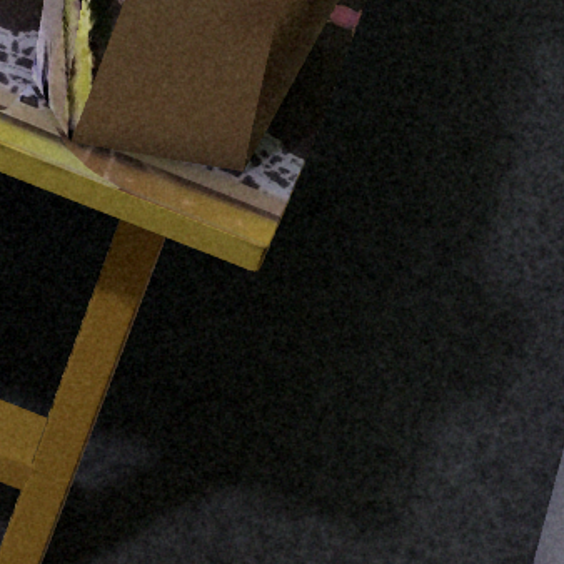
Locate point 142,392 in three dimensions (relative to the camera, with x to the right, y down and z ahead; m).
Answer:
(-0.063, 0.050, 1.182)

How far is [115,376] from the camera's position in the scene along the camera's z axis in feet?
3.886

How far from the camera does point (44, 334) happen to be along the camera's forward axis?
3.902ft

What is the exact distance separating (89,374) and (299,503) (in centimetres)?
18.9

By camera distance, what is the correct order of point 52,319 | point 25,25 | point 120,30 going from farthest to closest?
point 52,319
point 25,25
point 120,30

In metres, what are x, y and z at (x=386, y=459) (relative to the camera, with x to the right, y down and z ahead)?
(0.048, 0.082, 1.199)

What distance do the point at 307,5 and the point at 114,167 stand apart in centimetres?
8.8

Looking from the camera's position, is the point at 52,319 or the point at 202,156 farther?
the point at 52,319

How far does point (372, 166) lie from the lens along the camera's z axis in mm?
1345

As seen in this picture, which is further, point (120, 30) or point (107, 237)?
point (107, 237)

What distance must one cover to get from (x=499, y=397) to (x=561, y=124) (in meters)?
0.225

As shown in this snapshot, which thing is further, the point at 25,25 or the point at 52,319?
the point at 52,319

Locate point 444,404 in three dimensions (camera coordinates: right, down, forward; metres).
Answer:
(0.077, 0.058, 1.236)

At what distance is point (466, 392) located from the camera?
1.247 m

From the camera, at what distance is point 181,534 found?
1130 millimetres

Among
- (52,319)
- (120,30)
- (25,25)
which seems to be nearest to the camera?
(120,30)

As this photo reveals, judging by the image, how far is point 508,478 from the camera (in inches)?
47.83

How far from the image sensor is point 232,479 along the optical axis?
1162 millimetres

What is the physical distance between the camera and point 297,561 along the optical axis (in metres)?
1.140

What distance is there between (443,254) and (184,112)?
1.415 feet

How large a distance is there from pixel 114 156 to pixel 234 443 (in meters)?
0.299

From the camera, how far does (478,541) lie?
1.181m

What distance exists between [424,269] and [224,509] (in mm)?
209
